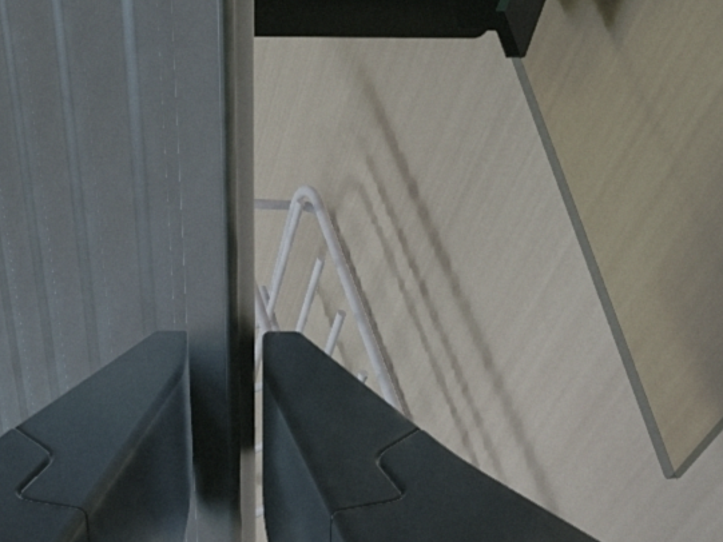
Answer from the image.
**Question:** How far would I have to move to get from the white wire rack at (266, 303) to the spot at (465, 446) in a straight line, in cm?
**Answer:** They're about 14.4 centimeters apart.

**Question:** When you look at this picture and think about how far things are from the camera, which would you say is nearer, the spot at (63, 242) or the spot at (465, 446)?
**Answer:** The spot at (63, 242) is nearer the lens.

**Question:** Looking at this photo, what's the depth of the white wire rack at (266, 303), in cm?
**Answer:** Roughly 58.4 centimeters.

